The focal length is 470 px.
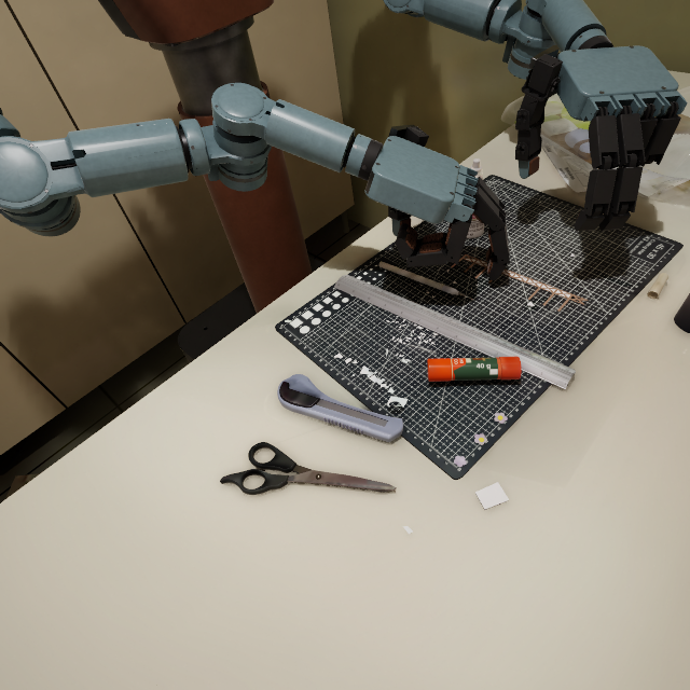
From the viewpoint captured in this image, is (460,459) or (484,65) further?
(484,65)

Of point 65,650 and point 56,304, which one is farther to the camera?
point 56,304

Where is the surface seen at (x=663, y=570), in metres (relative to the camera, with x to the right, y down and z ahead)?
(0.253, 0.179, 0.377)

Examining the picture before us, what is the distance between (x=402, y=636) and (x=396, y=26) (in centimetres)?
145.6

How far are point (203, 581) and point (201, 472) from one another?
108 millimetres

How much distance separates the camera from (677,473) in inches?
16.72

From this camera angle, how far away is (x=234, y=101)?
50.6cm

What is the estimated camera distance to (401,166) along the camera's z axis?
0.50 m

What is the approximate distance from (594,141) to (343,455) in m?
0.41

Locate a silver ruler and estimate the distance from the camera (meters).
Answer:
(495, 347), 0.534 meters

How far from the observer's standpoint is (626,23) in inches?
37.50

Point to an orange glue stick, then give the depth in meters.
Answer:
(482, 366), 0.496 meters

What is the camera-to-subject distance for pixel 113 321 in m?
1.37

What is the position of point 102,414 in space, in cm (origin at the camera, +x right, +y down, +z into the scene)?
(-76.6, 22.0, 150.1)

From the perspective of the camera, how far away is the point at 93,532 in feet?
1.52

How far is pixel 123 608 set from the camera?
412mm

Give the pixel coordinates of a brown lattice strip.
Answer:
(547, 287)

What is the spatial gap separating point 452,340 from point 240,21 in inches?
21.56

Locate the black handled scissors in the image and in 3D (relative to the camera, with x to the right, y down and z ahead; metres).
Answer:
[280, 480], at (-0.063, 0.132, 0.463)

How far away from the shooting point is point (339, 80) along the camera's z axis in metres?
1.58

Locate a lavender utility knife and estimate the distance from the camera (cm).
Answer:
[312, 398], 51.4 cm

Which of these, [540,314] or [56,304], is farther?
[56,304]
